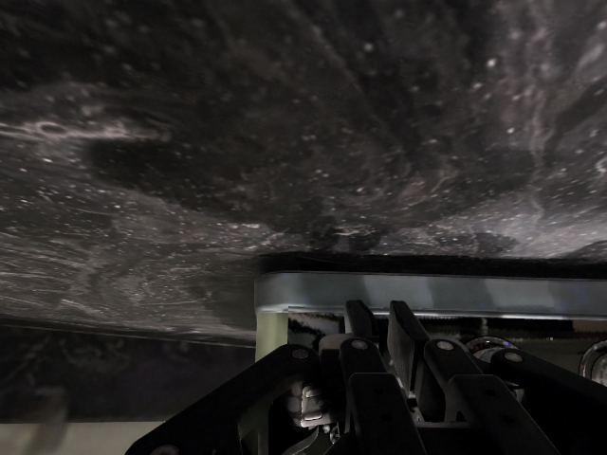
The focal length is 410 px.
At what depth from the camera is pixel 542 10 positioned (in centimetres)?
7.1

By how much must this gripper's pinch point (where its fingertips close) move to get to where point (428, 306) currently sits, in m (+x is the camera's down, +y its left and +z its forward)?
(-0.003, -0.028, 0.017)

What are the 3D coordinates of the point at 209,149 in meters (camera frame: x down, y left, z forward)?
(-0.022, 0.027, 0.114)

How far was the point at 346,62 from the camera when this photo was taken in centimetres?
8.3

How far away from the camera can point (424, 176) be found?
0.125 m

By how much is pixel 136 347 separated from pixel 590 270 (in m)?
0.510

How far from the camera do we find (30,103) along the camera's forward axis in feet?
0.320

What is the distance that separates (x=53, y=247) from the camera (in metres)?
0.200

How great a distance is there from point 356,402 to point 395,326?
0.069 meters

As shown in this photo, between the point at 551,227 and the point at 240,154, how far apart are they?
0.126 metres

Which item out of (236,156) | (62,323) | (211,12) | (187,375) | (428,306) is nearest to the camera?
(211,12)

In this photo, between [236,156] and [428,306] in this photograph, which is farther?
[428,306]

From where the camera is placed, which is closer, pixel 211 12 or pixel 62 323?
pixel 211 12

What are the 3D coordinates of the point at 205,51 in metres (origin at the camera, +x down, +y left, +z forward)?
(-0.035, 0.020, 0.081)

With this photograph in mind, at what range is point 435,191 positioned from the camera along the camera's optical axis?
0.135m

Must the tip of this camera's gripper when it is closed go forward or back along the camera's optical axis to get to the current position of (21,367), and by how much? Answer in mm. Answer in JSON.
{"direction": "forward", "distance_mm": 291}

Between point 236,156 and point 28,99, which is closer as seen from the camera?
point 28,99

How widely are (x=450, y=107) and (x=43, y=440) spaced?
0.558 metres

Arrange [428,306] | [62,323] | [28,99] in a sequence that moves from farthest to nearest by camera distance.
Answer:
[62,323] > [428,306] > [28,99]

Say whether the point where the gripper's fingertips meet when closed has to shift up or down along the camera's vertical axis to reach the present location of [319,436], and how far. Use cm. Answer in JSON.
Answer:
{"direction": "down", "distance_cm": 4.8}

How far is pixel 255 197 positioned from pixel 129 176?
0.041 meters

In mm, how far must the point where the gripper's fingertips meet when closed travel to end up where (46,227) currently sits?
146

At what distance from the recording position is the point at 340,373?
0.118m

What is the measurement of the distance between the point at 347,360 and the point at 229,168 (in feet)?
0.218

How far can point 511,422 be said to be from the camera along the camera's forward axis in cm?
8.6

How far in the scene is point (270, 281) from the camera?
0.193 metres

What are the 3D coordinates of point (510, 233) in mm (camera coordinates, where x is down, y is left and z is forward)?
(3, -85, 167)
